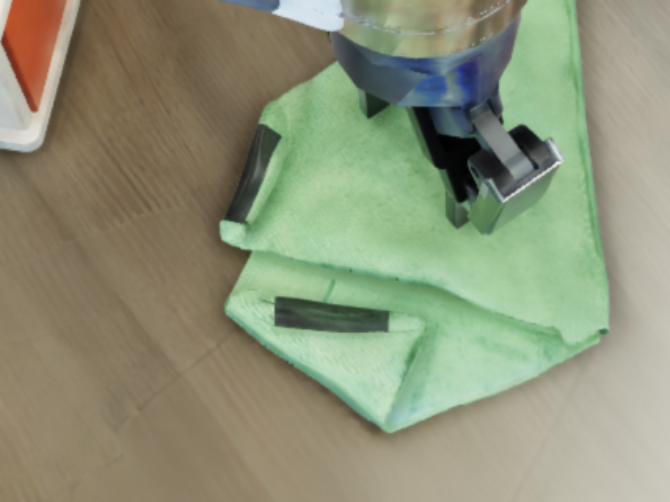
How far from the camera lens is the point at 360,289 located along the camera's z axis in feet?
3.048

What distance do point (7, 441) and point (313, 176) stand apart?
175mm

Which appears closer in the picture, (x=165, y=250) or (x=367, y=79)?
(x=367, y=79)

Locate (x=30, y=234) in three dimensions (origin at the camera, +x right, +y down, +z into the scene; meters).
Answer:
(-0.135, -0.007, 0.951)

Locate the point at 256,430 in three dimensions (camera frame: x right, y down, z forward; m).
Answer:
(-0.033, 0.076, 0.910)

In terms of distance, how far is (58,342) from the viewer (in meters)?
0.930

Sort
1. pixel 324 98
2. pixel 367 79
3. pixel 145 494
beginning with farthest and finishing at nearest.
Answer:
pixel 324 98 > pixel 145 494 > pixel 367 79

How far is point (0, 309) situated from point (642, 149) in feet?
0.954

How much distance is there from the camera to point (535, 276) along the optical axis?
0.922 m

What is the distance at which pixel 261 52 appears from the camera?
3.209ft

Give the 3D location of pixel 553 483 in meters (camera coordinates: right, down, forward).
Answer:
(0.091, 0.097, 0.894)

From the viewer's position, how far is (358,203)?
939 millimetres

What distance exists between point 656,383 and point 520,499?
0.254ft

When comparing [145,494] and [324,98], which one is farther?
[324,98]

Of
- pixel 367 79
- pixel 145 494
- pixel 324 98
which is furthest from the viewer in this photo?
pixel 324 98

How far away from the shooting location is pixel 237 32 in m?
0.983

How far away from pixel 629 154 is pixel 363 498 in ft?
0.640

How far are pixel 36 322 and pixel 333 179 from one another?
0.144 metres

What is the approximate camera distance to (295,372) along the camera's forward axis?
0.919 m

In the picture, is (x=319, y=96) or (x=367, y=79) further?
(x=319, y=96)

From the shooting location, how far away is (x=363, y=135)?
3.113 feet

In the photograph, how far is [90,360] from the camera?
0.927 metres

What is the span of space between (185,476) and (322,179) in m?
0.144
